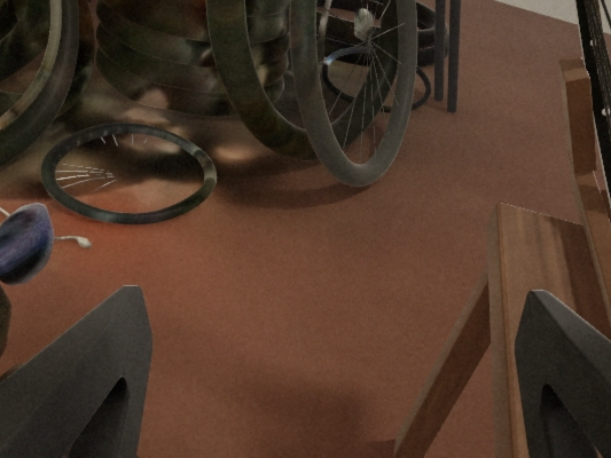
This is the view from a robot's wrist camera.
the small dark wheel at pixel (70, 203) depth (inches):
43
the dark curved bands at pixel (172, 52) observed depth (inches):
53
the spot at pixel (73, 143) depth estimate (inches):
49
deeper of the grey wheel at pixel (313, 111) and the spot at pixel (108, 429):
grey wheel at pixel (313, 111)
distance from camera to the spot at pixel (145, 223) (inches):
43
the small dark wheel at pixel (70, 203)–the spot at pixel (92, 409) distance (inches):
42
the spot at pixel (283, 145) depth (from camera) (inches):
49
